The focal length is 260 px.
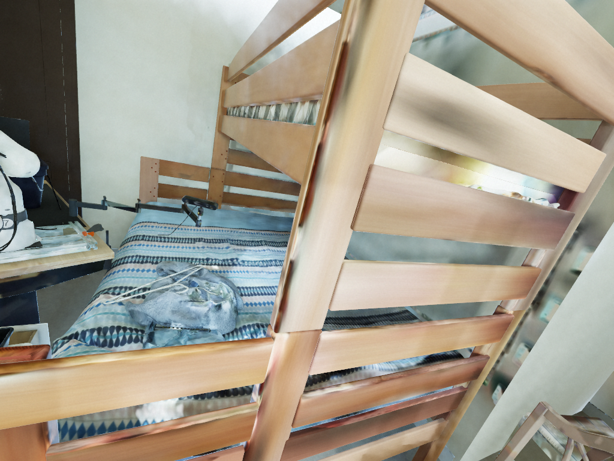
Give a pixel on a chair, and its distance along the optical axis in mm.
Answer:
[573,435], 697 mm

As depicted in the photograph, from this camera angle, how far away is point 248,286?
55.41 inches

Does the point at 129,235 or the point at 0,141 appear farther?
the point at 129,235

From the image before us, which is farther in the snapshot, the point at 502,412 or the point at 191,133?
the point at 191,133

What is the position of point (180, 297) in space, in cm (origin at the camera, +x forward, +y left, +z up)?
(100.7, 48.4, -25.6)

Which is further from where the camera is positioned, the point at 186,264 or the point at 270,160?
the point at 186,264

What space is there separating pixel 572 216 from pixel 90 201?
9.906 feet

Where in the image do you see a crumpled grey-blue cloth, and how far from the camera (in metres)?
(214, 292), 1.175 metres

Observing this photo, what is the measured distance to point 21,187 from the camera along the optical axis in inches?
52.47

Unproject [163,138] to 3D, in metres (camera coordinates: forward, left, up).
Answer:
(2.231, 1.219, 0.776)

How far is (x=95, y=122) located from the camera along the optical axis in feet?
6.645

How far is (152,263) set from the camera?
1395 millimetres

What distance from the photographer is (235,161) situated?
2.415 metres

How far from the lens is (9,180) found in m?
0.971

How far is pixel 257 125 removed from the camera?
1.062 metres

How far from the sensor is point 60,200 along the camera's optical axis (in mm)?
1585

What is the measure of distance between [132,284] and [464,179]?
4.481 ft

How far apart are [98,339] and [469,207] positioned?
117.4cm

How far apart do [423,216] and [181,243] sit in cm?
152.3
